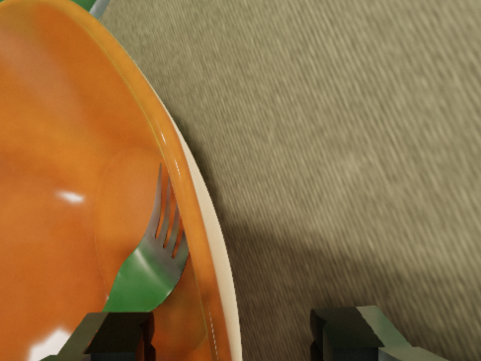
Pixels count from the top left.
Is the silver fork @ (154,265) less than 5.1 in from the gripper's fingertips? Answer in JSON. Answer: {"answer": true}
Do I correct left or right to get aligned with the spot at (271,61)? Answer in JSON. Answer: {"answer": "right"}
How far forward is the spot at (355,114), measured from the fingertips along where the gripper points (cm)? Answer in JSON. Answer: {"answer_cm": 1.5}
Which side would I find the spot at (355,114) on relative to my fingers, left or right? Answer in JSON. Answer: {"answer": "right"}
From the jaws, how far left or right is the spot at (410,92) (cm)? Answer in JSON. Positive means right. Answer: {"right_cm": 4.4}
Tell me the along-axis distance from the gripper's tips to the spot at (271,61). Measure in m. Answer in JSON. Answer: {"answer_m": 0.034}
